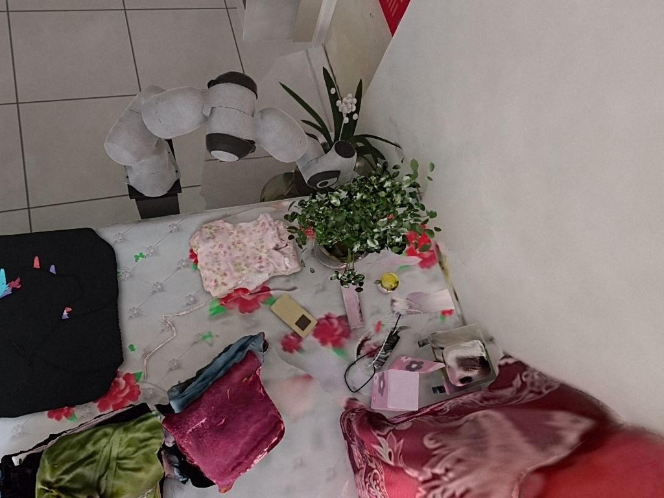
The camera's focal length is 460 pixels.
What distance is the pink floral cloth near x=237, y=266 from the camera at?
1.54 m
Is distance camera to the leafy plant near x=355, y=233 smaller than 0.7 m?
No
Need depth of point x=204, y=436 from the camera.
1.15 m
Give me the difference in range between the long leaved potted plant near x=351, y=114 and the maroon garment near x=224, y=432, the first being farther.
0.69 m
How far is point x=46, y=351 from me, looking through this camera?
1.35 m
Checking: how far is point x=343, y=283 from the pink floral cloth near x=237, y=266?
0.36 m
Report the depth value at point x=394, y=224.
1.41 m
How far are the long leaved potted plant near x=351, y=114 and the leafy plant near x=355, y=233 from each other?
0.67 m
